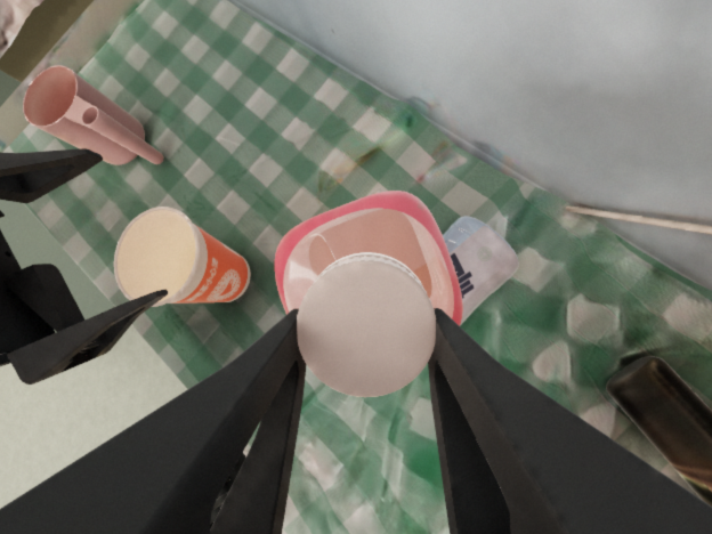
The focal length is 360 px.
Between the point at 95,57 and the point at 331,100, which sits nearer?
the point at 331,100

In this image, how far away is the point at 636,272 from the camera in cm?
32.5

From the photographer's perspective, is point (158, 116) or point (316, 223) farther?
point (158, 116)

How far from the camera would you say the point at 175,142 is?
0.50 metres

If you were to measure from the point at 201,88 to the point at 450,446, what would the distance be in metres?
0.56

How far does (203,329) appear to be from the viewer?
0.43 m

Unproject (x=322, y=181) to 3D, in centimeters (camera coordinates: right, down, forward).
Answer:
(-3.8, -9.9, 43.5)

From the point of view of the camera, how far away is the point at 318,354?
0.09 m

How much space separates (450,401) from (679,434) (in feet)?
0.99

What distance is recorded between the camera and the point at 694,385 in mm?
294

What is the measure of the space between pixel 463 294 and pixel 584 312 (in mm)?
126

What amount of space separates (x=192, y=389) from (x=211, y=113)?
0.52m

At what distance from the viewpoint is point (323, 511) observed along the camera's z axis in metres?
0.35

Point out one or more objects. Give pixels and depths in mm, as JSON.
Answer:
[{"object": "pink cup", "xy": [46, 107], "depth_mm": 463}, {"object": "orange paper cup", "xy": [162, 236], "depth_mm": 382}]

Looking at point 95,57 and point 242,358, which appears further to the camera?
point 95,57

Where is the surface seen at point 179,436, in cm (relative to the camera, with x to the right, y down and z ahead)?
(-2.4, 2.3, 5.0)

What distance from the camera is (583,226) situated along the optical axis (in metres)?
0.35

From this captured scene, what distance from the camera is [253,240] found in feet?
1.45
